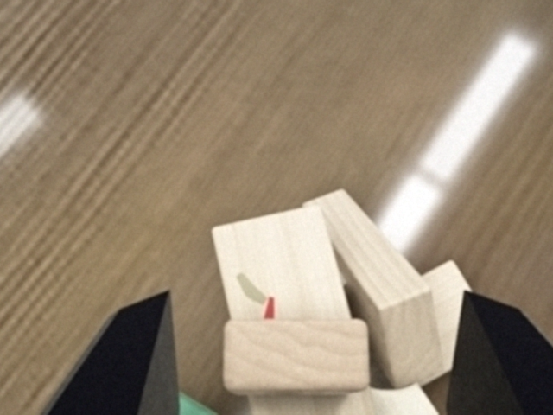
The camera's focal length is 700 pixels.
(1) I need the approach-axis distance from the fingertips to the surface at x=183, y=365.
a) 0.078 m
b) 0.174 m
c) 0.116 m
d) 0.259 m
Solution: a
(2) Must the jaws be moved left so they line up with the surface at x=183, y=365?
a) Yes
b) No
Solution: a
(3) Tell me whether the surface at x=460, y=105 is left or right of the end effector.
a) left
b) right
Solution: b
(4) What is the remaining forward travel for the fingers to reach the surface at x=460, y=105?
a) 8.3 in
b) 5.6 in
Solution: b
